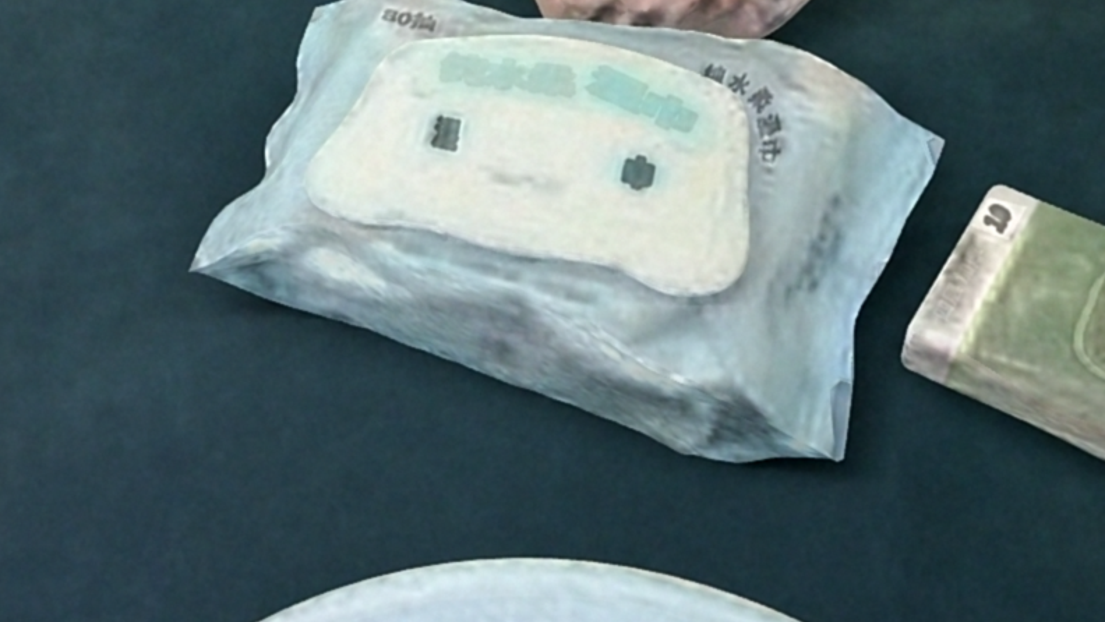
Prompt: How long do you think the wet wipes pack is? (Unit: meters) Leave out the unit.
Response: 0.178

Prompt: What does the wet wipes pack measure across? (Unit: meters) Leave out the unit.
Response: 0.110

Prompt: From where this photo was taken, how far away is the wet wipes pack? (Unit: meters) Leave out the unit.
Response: 0.343

